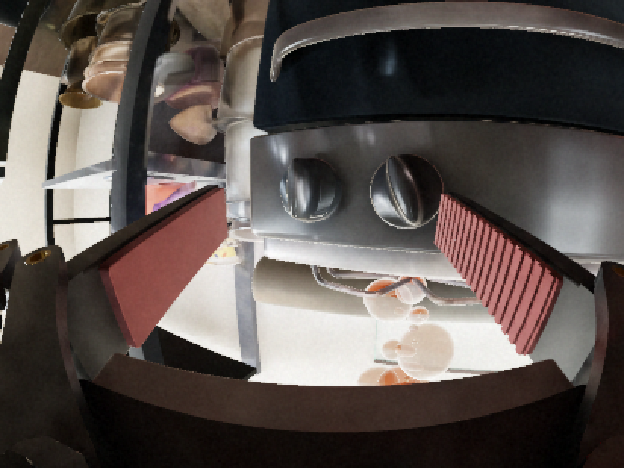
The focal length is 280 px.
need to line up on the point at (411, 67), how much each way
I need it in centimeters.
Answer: right 5.5 cm, up 7.9 cm
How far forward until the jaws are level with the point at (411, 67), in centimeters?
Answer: 7.7 cm
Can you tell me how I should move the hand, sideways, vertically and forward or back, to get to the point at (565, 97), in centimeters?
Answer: right 15.8 cm, up 7.0 cm, forward 3.3 cm
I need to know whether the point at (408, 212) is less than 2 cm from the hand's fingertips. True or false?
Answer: false
